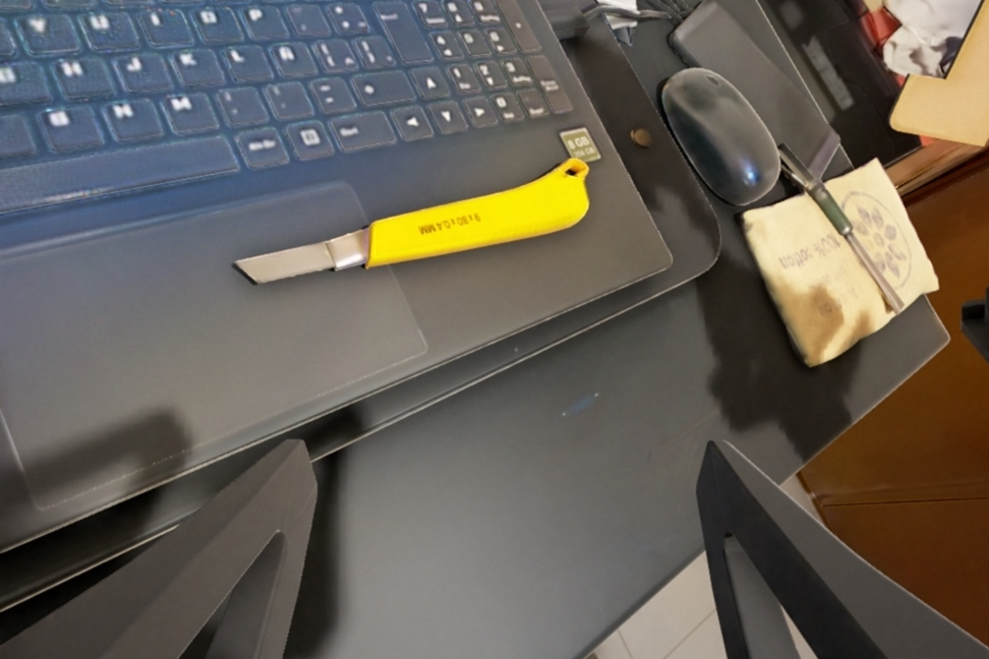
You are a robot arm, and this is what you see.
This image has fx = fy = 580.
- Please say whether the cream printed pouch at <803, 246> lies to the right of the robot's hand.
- Yes
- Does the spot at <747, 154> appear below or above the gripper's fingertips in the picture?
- Above
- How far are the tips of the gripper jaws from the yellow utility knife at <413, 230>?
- Around 14.0 cm
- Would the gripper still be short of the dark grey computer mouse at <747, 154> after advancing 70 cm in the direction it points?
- No
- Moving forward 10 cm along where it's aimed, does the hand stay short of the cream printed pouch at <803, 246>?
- Yes
